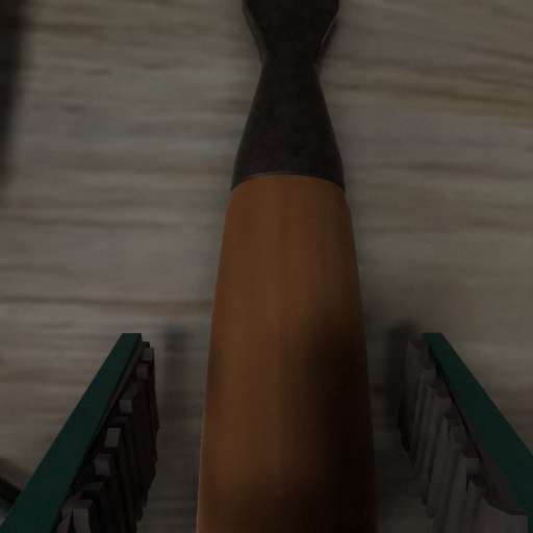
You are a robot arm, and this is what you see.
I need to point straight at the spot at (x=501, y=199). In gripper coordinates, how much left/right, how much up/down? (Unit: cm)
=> right 6.4 centimeters, then up 2.8 centimeters
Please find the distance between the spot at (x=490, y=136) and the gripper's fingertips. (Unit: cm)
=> roughly 9.3 centimeters
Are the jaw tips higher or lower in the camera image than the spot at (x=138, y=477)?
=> higher
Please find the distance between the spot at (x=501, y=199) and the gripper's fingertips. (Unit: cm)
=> roughly 8.4 centimeters
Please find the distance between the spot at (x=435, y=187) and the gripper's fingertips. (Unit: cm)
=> roughly 7.1 centimeters
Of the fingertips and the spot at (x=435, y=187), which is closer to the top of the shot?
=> the spot at (x=435, y=187)
